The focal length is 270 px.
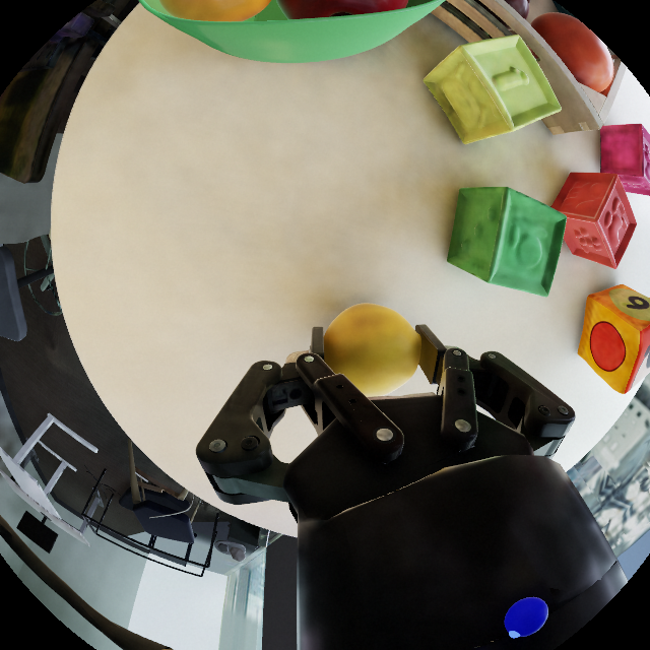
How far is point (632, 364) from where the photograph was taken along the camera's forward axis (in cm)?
13.2

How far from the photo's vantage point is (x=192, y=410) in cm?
22.4

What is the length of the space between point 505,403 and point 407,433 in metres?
0.062

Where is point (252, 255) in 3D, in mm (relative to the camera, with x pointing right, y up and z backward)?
(-47, 45, -170)

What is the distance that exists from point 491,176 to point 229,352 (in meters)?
0.234

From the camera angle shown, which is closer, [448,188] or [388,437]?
[388,437]

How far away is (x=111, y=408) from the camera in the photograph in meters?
0.226

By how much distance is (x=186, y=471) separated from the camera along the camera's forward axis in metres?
0.266

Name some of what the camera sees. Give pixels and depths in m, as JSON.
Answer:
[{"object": "yellow-green cube", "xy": [478, 95], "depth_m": 0.095}, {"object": "red cube", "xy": [598, 195], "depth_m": 0.112}, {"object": "swivel chair", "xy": [17, 328], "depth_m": 0.631}, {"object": "green bowl", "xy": [262, 30], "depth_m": 0.055}, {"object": "green cube", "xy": [508, 221], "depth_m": 0.116}]

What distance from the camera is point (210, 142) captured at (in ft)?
0.449

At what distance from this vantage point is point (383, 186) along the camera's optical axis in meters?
0.154

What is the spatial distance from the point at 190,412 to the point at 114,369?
0.287 ft

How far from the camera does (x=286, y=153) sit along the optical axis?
0.144 metres

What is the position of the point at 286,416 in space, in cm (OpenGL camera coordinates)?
(-3.3, -8.0, -22.8)

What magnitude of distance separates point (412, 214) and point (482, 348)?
0.128m

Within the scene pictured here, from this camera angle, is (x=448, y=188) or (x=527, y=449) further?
(x=448, y=188)

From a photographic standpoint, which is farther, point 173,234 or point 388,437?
point 173,234

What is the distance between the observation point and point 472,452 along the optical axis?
7.0 centimetres
